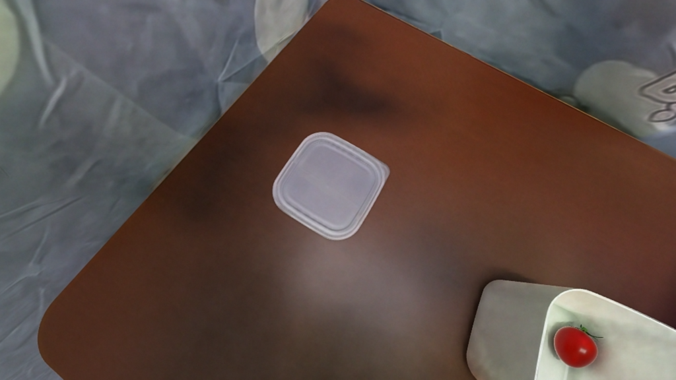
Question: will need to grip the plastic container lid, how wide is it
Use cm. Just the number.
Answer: 11.6

